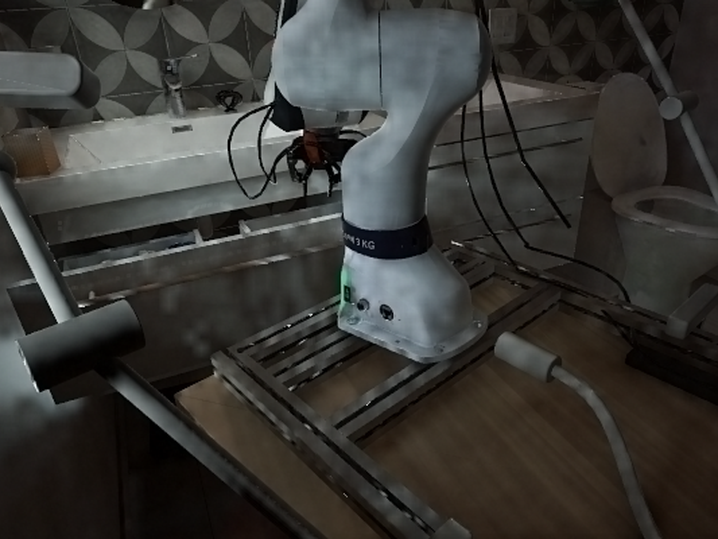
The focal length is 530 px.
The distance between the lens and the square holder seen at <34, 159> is 105 cm.
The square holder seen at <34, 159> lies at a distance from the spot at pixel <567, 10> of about 182 cm.
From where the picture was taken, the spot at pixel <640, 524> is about 49 cm away.
